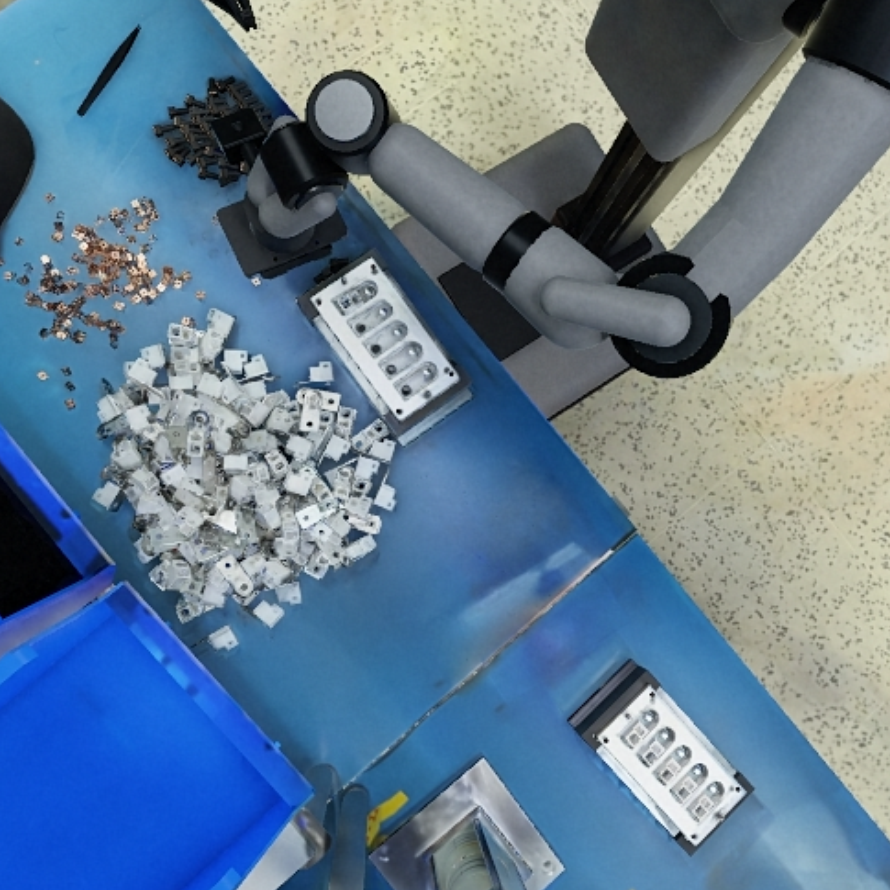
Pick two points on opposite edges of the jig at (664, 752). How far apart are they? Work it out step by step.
Actual span: about 10.0 cm
Endpoints: (627, 787), (695, 725)
Span in pixels = sqrt((695 - 627)^2 + (787 - 725)^2) = 92 px
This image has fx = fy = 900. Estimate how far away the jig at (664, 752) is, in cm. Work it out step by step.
Distance from the camera = focal length * actual span / span in pixels = 900 * 10.0 / 92 = 97.8 cm
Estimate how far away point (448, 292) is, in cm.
170.1
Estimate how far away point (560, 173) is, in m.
1.76
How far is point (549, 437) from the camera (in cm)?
102.6
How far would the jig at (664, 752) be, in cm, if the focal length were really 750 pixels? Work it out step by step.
Distance from the camera = focal length * actual span / span in pixels = 750 * 10.0 / 92 = 81.5 cm
